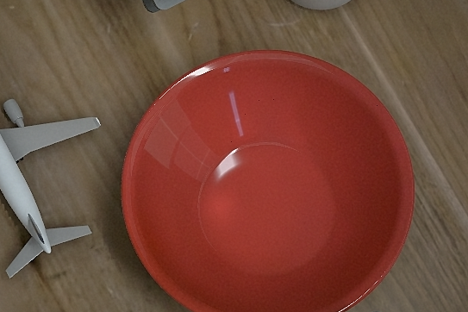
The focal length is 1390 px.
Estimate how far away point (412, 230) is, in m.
0.831
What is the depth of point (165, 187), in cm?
81.5
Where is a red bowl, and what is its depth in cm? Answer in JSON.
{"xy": [283, 235], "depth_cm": 82.7}
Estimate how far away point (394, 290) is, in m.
0.820
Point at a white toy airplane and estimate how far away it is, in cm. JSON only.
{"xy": [0, 159], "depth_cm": 82.9}
